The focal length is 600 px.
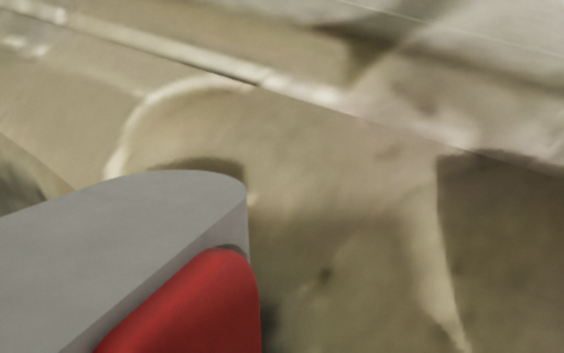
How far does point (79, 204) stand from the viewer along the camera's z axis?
64 millimetres

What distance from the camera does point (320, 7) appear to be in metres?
0.135

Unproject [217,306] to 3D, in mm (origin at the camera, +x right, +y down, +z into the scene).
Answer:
(-6, 12, 54)

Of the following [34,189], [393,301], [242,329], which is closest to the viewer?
[242,329]

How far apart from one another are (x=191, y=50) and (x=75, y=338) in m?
0.109

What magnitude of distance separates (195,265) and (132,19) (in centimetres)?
10.4

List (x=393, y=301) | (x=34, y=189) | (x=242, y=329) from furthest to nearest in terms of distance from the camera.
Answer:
1. (x=34, y=189)
2. (x=393, y=301)
3. (x=242, y=329)

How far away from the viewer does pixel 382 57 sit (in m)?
0.128

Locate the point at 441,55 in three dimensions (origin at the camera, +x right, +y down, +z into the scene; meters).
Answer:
(0.033, -0.025, 0.127)

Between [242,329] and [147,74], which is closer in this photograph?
[242,329]

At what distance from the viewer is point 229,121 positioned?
134 millimetres

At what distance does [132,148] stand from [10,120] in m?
0.029

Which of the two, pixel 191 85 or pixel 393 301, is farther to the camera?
pixel 191 85

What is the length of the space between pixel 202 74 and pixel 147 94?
0.014 meters

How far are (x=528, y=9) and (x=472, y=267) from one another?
5.2 cm

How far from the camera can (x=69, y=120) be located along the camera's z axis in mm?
134

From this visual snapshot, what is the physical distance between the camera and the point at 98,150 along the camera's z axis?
130 mm

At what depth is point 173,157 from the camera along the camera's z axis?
5.10 inches

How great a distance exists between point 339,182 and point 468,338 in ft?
0.128

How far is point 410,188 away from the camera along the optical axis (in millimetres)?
126

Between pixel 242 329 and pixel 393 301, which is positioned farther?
pixel 393 301

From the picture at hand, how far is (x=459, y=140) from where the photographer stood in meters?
0.130

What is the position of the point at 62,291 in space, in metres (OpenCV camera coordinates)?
(-0.017, 0.009, 0.046)
